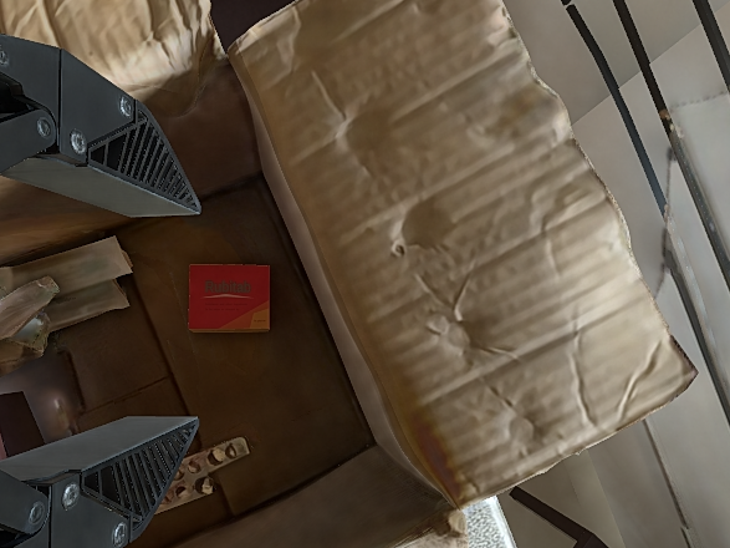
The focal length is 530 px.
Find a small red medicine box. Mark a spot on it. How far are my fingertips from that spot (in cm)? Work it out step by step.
Where the fingertips would meet: at (175, 315), depth: about 19.7 cm
Small red medicine box: at (236, 293), depth: about 44.6 cm
Forward = object depth - fingertip depth = 44.6 - 19.7 = 24.9 cm
Right of the fingertips: about -4.0 cm
Down from the fingertips: about -0.3 cm
Distance = sqrt(forward^2 + right^2 + down^2) = sqrt(24.9^2 + (-4.0)^2 + (-0.3)^2) = 25.2 cm
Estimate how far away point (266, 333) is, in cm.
47.9
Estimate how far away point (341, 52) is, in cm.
25.9
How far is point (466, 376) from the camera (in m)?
0.259
